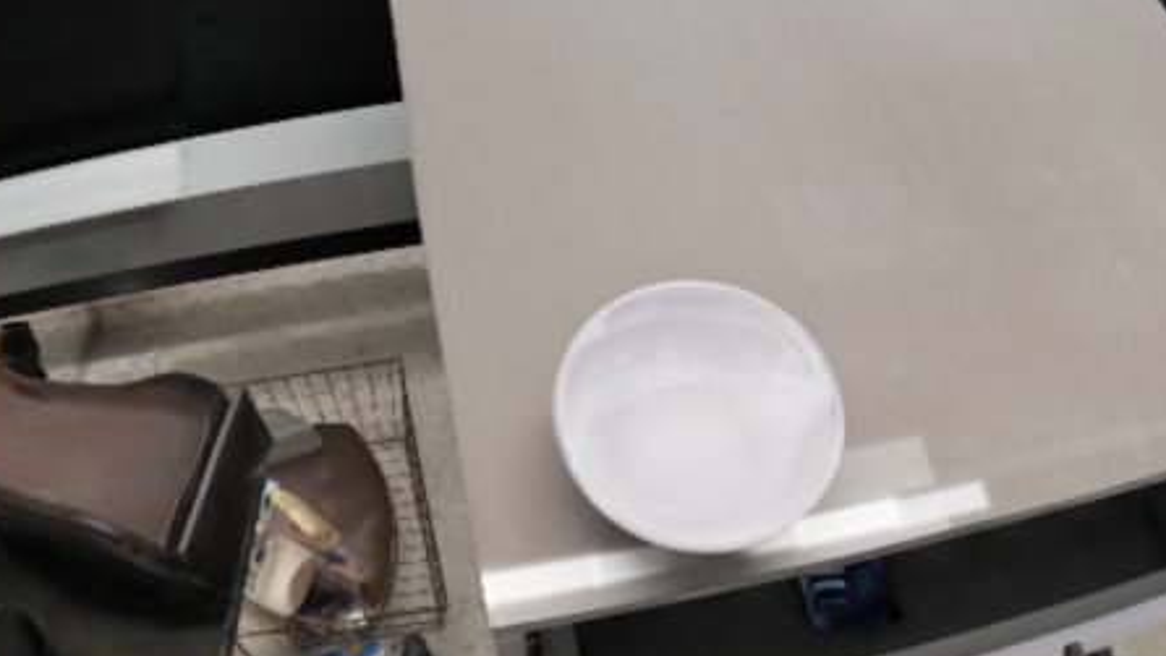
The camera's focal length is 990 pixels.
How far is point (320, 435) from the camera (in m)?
1.299
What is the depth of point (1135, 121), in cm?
60.8
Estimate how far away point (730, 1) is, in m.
0.635
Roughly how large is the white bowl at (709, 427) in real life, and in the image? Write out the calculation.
Physical size: about 13.1 cm
Edge pixels: (567, 351), (830, 483)
Size in pixels = sqrt((830 - 567)^2 + (483 - 351)^2) = 294 px
